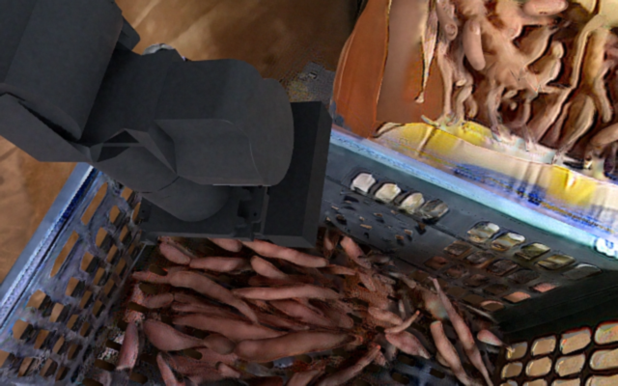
<question>How far back from the lens is the spot at <58, 121>? Measure in inches.</question>
<answer>About 10.2 inches</answer>
<question>How far back from the lens is the reddish roots near <173, 338>? Measure in inches.</question>
<answer>About 24.5 inches</answer>
<question>How far back from the lens is the root near <292, 348>? Measure in inches.</question>
<answer>About 23.3 inches</answer>
<question>How far back from the lens is the spot at <330, 244>? Measure in inches.</question>
<answer>About 26.1 inches</answer>
